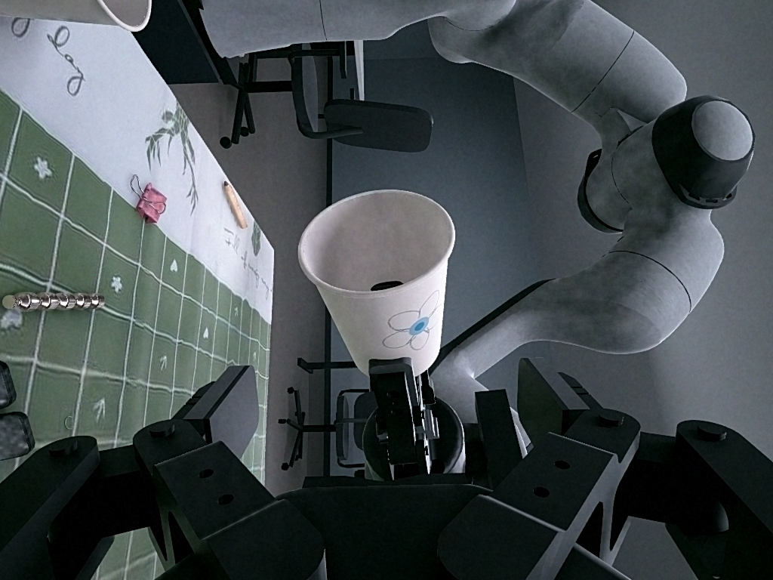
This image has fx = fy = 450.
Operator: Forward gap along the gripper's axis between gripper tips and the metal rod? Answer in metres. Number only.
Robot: 0.146
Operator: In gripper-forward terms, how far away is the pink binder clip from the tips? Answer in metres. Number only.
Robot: 0.285
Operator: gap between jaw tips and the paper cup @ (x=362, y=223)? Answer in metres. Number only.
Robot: 0.113
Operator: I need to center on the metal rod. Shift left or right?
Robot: left
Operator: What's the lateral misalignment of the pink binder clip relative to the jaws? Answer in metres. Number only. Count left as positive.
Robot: +0.219
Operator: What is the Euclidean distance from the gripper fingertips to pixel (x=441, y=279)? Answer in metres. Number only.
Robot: 0.066
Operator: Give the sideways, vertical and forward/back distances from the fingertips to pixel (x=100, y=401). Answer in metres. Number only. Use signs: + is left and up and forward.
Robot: +0.218, -0.095, +0.173
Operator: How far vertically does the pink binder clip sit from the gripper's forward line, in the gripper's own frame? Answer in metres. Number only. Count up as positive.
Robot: +0.051
